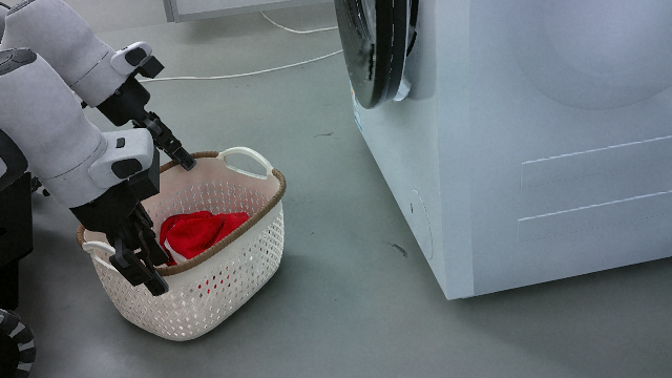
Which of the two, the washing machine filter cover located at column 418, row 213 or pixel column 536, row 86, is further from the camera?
washing machine filter cover located at column 418, row 213
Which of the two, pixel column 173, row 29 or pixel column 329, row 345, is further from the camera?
pixel column 173, row 29
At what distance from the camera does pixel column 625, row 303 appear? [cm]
106.8
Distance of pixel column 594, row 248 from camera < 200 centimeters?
Yes
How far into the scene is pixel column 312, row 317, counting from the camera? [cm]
109.6
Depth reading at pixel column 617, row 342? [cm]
100.5
